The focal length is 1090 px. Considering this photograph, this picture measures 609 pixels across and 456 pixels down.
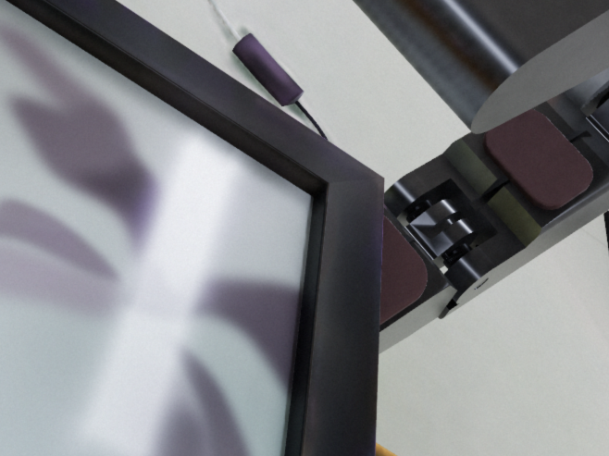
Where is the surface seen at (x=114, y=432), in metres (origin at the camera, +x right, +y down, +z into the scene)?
(-0.029, 0.031, 0.165)

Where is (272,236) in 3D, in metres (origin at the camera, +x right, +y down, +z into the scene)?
(-0.007, 0.002, 0.222)

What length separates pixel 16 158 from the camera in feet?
0.62

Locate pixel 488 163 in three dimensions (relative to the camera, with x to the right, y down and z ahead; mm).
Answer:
(51, -18, 308)

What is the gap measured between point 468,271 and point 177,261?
12.0cm

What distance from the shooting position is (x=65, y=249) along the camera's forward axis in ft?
0.60

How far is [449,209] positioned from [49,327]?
15.9 cm

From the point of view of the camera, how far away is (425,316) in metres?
0.30

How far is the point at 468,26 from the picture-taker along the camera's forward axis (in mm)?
179

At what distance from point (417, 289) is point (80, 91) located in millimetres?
109

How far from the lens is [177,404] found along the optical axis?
0.579ft

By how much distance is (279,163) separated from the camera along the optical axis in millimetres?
236

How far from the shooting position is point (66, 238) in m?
0.18

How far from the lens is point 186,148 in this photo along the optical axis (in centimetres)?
22.3

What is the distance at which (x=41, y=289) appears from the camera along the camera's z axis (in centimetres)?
17.3

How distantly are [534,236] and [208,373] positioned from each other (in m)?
0.14

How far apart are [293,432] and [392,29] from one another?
71 mm
